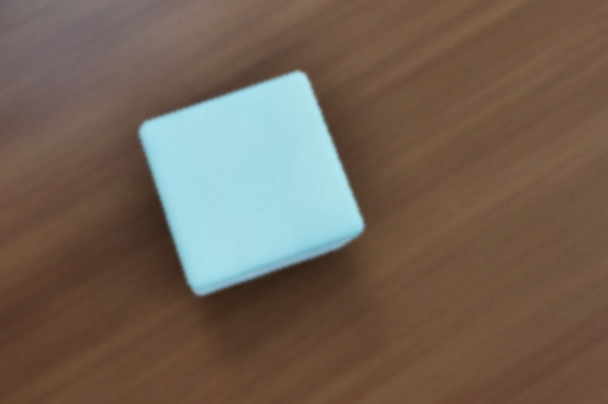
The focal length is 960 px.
true width of the blue cube: 0.023 metres
